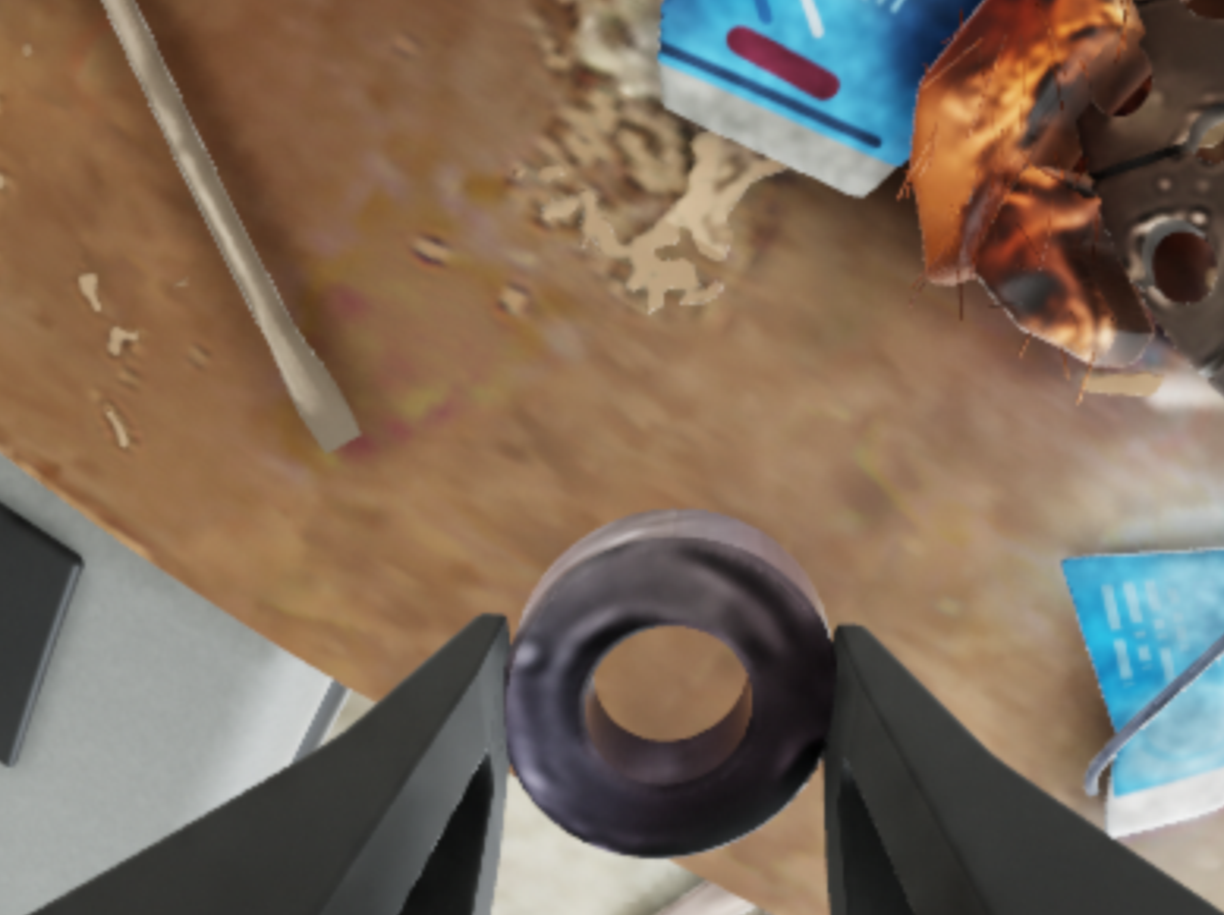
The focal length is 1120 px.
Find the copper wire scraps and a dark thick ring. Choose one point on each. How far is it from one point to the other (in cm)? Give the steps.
Copper wire scraps: at (1049, 42), depth ≈ 15.4 cm
Dark thick ring: at (545, 677), depth ≈ 11.1 cm
Offset across the image ≈ 10.9 cm
Depth offset = 15.4 - 11.1 = 4.3 cm
Straight-line distance = √(offset across the image² + depth offset²) = √(10.9² + 4.3²) = 11.7 cm
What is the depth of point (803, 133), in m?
0.176
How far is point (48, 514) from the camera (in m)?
0.521
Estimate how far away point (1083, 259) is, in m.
0.165
